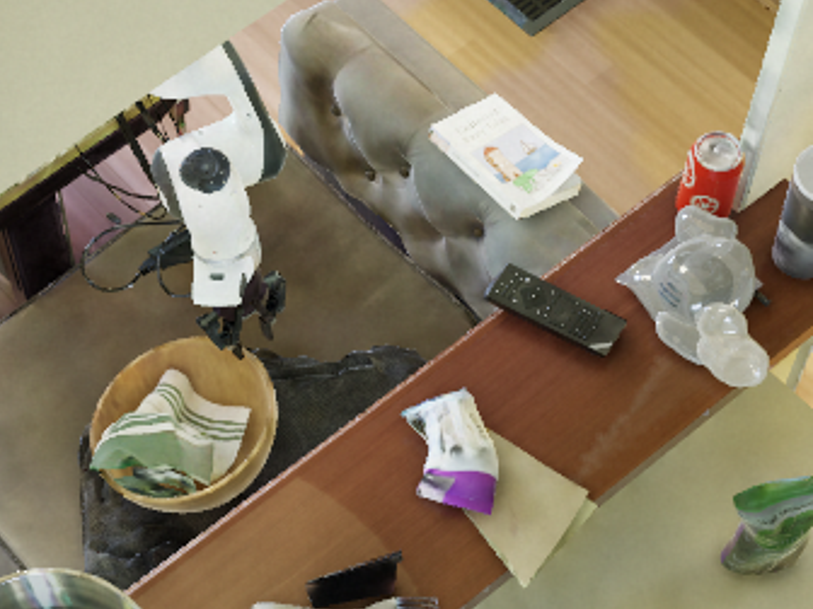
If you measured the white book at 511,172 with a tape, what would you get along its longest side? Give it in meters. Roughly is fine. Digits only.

0.2

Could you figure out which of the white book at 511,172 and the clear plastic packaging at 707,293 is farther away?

white book

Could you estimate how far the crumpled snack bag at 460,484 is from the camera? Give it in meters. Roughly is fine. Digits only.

2.1

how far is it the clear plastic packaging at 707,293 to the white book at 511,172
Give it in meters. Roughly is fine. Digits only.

0.6

